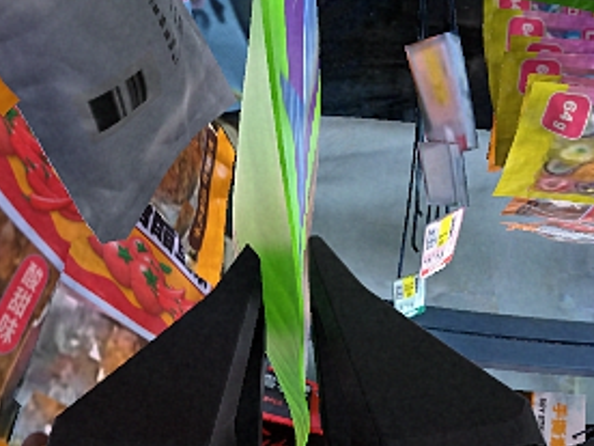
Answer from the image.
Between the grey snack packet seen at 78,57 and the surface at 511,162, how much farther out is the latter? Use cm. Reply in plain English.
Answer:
It's 23.3 centimetres deeper.
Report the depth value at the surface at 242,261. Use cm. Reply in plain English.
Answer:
The camera is 9.7 centimetres from the surface at 242,261.
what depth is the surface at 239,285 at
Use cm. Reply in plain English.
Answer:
That's 8.5 centimetres.
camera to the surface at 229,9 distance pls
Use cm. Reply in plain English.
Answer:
The surface at 229,9 sits about 28.0 centimetres away.
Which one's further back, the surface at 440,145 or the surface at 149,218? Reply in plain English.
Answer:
It would be the surface at 440,145.
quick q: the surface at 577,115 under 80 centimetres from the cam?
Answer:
Yes.
